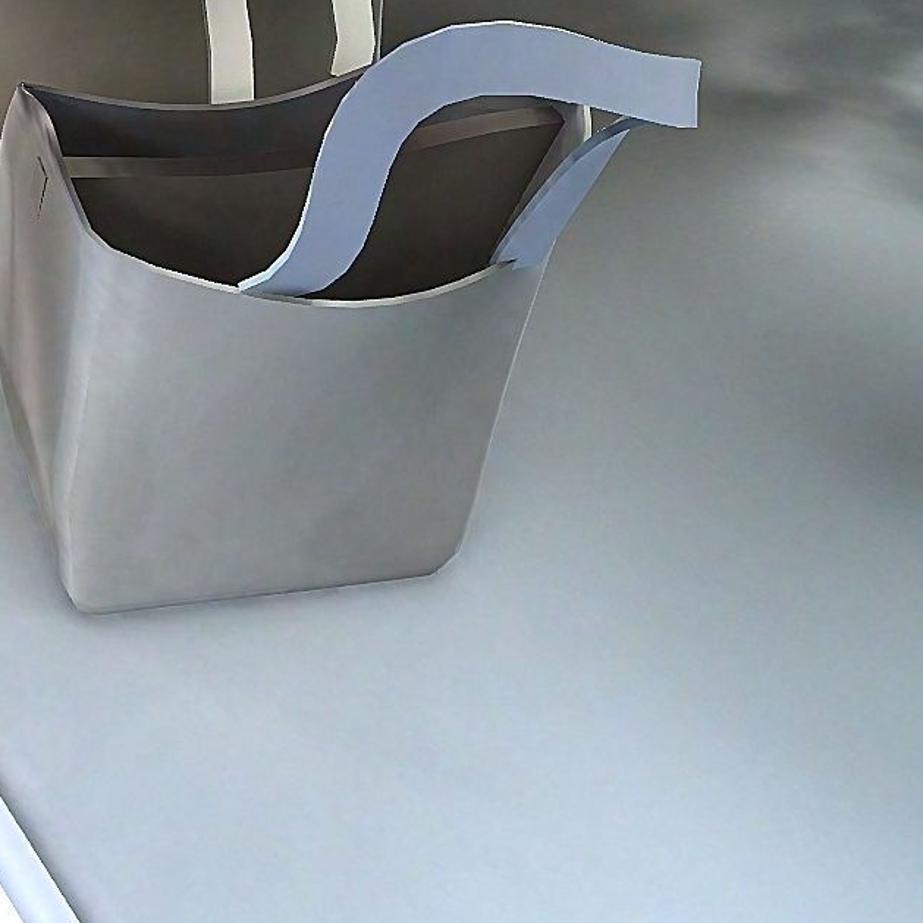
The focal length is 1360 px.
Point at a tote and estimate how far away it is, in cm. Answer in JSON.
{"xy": [225, 297], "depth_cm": 45.2}
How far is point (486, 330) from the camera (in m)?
0.532
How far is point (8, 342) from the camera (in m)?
0.599
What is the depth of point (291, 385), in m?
0.493
